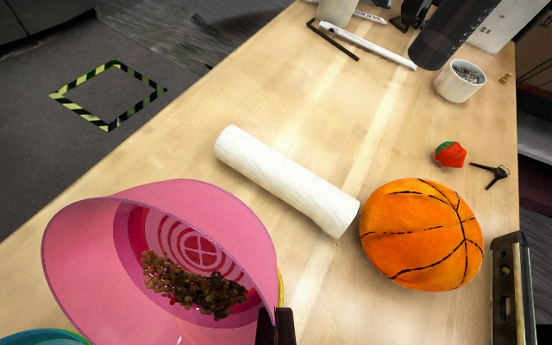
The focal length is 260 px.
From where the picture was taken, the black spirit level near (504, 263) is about 355 mm away.
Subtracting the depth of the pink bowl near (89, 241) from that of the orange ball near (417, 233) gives 127 mm.
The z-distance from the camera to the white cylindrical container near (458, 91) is 532 mm.
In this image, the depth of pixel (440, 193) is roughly 284 mm.
